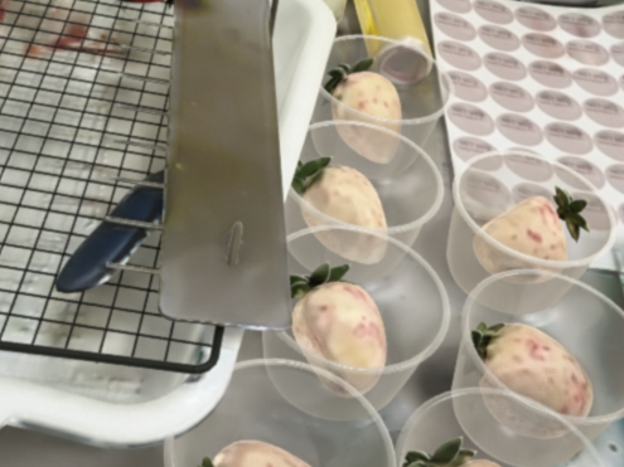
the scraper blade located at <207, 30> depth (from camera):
556 mm
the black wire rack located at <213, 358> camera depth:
392 mm
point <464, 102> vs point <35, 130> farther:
point <464, 102>
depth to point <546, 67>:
761 mm
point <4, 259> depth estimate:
502 mm
